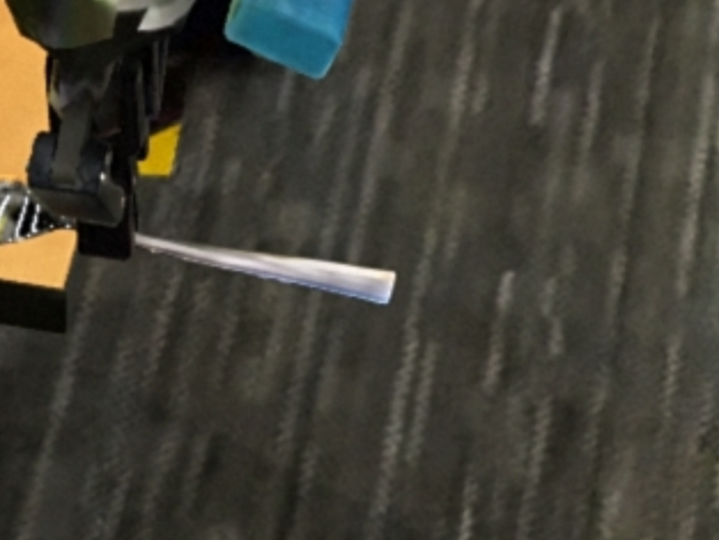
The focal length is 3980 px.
the metal spoon at (17, 219) depth (m): 1.55
the point at (212, 28) depth from viewpoint (m): 2.78
the point at (660, 251) range from camera (m): 2.69
the point at (315, 407) camera depth (m): 2.57
the metal spoon at (17, 219)–the point at (212, 28) distance (m): 1.23
the point at (554, 173) depth value (m): 2.74
viewer distance to the point at (125, 467) (m): 2.53
